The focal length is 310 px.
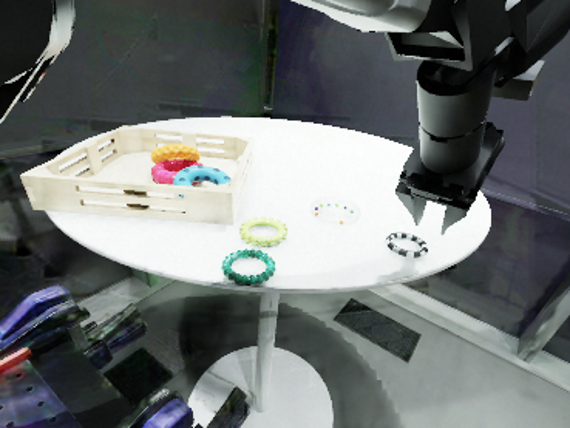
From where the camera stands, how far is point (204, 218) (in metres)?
0.461

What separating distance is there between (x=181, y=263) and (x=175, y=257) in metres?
0.016

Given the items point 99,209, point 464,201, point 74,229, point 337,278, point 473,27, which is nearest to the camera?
point 473,27

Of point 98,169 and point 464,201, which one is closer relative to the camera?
point 464,201

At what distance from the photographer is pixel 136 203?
1.487 feet

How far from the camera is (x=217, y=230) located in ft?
1.479

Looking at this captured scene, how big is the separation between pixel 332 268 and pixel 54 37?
332mm

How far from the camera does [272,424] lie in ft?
3.828

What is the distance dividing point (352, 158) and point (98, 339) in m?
0.666

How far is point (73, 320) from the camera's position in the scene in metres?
0.387

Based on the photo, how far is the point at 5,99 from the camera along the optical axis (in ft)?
0.429

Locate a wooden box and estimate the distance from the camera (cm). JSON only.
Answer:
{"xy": [128, 164], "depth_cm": 64.8}

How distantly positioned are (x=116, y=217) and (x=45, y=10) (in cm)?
39.2

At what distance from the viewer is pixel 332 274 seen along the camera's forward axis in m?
0.379

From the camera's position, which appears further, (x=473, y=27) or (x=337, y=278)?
(x=337, y=278)

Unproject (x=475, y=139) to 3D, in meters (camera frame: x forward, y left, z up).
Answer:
(0.282, -0.173, 0.064)

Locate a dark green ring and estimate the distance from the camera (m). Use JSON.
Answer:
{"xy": [266, 277], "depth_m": 0.352}

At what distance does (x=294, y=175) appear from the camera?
67.5 centimetres

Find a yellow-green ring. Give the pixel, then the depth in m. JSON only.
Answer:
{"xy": [281, 237], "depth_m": 0.426}

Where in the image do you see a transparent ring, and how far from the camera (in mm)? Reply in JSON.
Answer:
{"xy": [340, 221], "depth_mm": 472}

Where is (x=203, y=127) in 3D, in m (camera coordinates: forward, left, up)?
(0.972, 0.240, 0.248)
